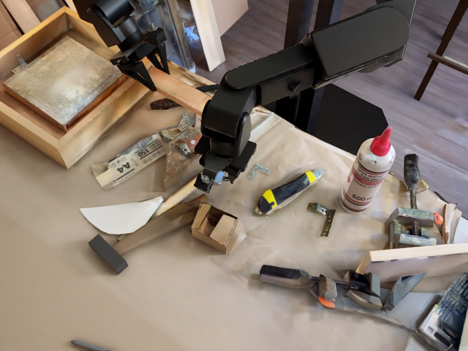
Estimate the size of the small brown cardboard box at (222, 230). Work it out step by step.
True size ≈ 10.1 cm
Edges: (195, 216), (241, 240)
Size in pixels = sqrt((241 - 195)^2 + (240 - 216)^2) = 52 px
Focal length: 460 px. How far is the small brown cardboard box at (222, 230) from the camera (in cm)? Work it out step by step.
Distance = focal length * true size / size in pixels = 460 * 10.1 / 52 = 89.3 cm
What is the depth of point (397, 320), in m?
0.817
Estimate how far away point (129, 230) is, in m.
0.903
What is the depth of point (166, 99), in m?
1.077
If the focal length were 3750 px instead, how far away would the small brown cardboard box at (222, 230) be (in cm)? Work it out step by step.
Distance = focal length * true size / size in pixels = 3750 * 10.1 / 52 = 728.4 cm
